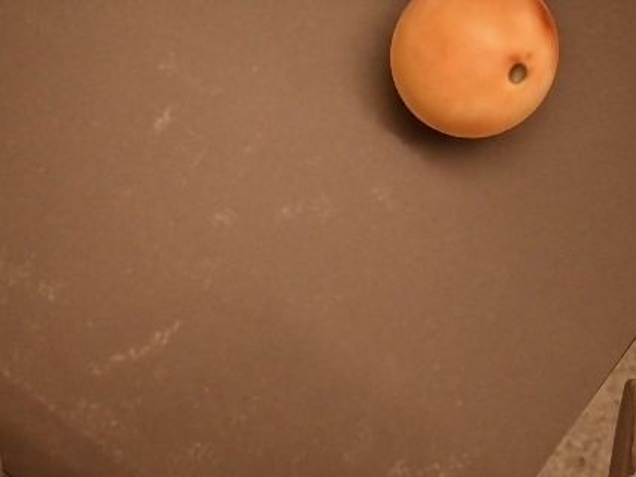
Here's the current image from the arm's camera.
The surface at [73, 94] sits 308 millimetres from the camera.
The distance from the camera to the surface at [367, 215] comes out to 319 millimetres.
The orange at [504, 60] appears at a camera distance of 270 millimetres.
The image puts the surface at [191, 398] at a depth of 310 millimetres.
